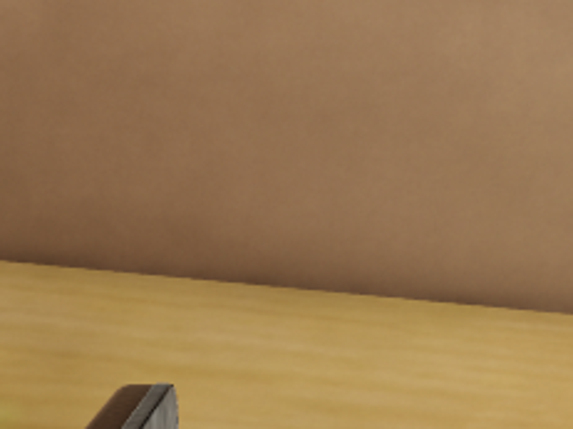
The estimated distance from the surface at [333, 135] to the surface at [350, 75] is 2.1 cm.
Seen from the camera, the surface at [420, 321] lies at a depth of 40.5 cm.
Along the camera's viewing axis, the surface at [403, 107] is 38.8 cm out.
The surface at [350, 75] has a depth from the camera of 38.5 cm.
